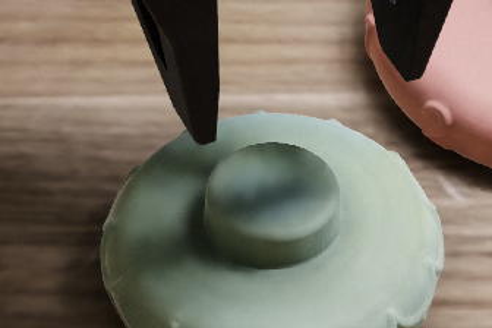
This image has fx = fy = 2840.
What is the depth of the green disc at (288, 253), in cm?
54.8
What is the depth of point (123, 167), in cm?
58.3
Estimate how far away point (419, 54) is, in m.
0.52
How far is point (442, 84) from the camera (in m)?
0.58
